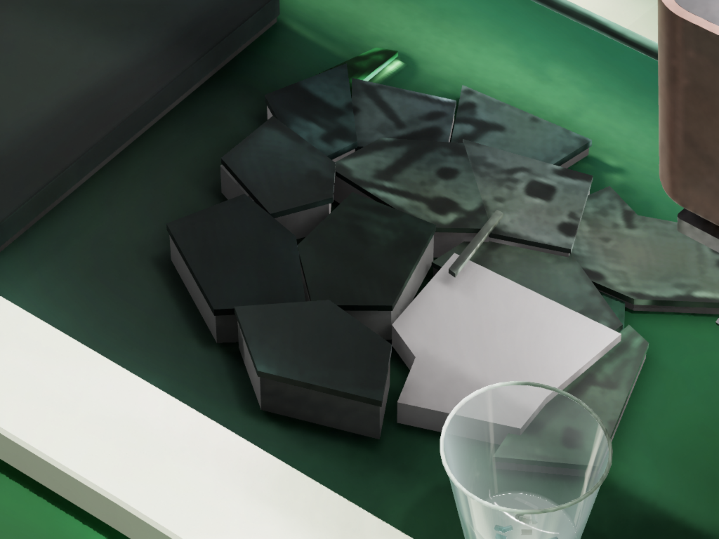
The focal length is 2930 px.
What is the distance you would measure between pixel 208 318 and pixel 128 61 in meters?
0.155

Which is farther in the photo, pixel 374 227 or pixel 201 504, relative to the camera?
pixel 374 227

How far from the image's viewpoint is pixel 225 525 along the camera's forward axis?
1.077m

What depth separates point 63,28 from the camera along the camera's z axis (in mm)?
1279

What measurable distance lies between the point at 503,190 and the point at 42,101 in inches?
7.94

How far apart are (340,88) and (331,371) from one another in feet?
0.588

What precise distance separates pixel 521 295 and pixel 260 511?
0.496 feet

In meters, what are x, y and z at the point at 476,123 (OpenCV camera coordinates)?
(0.050, -0.062, 1.243)

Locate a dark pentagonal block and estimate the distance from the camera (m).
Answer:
(225, 239), 1.174 m

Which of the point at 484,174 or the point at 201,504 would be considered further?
the point at 484,174

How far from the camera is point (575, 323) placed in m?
1.150

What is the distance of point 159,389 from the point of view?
3.702ft

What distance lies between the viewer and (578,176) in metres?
1.209

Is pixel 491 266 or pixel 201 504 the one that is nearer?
pixel 201 504

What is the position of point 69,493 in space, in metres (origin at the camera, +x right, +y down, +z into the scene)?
(-0.109, 0.085, 1.106)

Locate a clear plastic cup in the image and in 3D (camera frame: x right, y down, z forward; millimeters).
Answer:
(530,429), at (63, 59, 1083)

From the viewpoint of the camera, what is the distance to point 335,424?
3.685 feet

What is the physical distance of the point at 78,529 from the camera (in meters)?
1.099

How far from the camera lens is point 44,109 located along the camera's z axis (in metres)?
1.240
